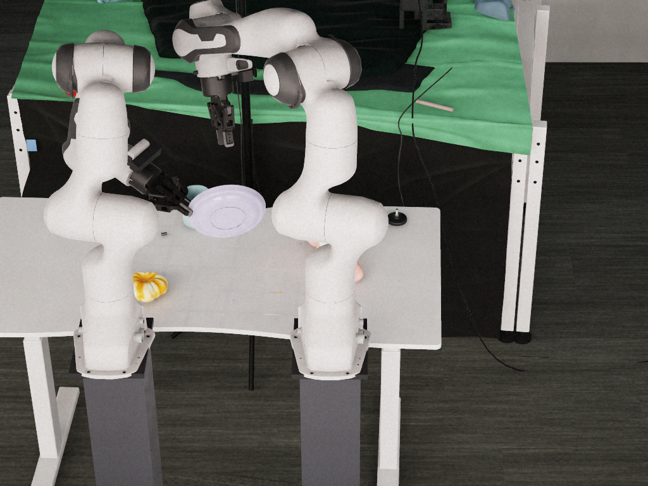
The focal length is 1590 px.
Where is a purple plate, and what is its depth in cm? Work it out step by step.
Position in the image: (245, 209)
Endpoints: (193, 211), (265, 211)
Span in the image = 265 - 193 = 72 px
Physical span: about 17.8 cm
Depth = focal length * physical span / span in the image = 1590 * 17.8 / 72 = 393.1 cm
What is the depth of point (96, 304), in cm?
356.6
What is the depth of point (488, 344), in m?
4.936
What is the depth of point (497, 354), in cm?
489.8
